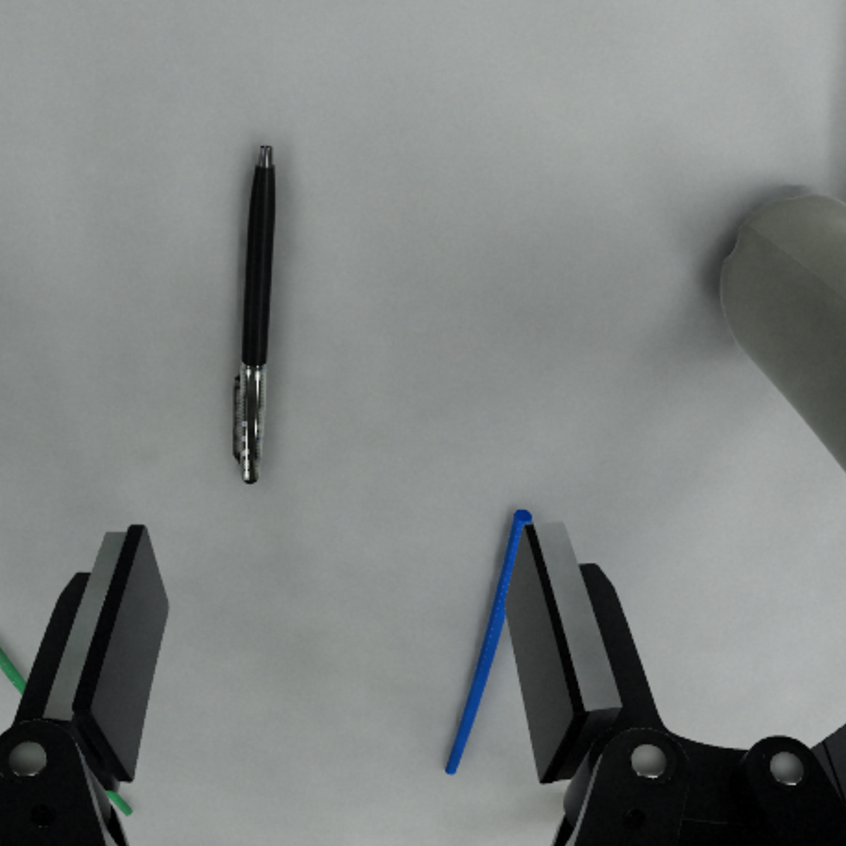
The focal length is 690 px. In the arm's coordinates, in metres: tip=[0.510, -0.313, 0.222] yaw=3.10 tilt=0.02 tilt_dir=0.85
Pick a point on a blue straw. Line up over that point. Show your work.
Blue straw: at (486, 664)
Where the gripper would land: (347, 261)
Offset right in the picture ≈ 0.076 m
Offset up in the picture ≈ -0.218 m
Picture right, in the arm's axes = (cos(yaw), sin(yaw)) = (cos(3.10), sin(3.10)) = (-0.999, 0.042)
Picture up, in the arm's axes = (-sin(yaw), cos(yaw)) = (-0.042, -0.999)
Move = offset right × picture right + offset up × picture up = 0.076 × (-0.999, 0.042) + (-0.218) × (-0.042, -0.999) = (-0.067, 0.221) m
Goal = tip + move = (0.510, -0.313) + (-0.067, 0.221) = (0.443, -0.092) m
Distance to move = √((-0.067)² + 0.221²) = 0.231 m
Lined up before moving (within 0.02 m)? 0.231 ≥ 0.02, so no
